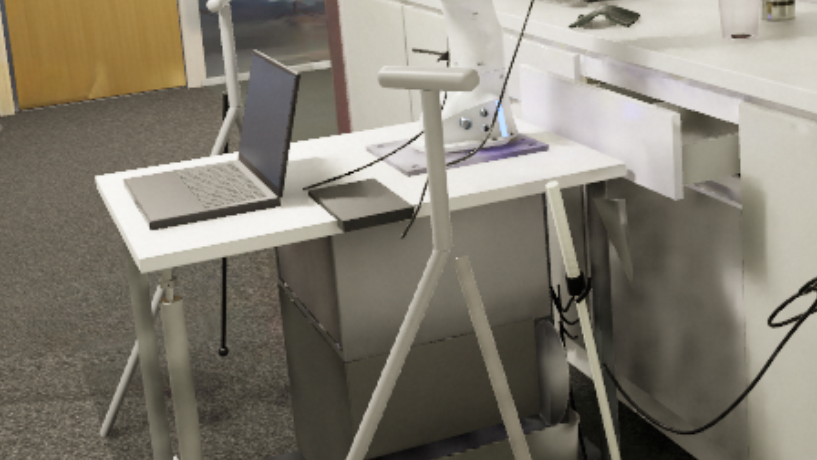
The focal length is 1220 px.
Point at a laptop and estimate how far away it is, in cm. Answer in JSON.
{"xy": [205, 187], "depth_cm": 227.2}
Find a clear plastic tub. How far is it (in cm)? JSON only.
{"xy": [737, 6], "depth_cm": 242.5}
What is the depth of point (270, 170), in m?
2.230
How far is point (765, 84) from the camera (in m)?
2.103
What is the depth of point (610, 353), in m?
2.423
